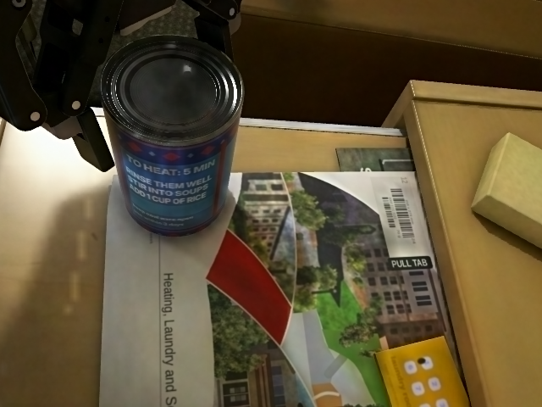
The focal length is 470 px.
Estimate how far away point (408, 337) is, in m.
0.32
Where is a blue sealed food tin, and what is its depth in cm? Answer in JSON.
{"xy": [180, 167], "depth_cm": 24.6}
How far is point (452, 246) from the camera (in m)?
0.33
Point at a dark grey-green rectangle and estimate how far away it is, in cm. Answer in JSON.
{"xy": [368, 155], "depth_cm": 39.0}
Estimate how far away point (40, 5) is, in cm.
131.9
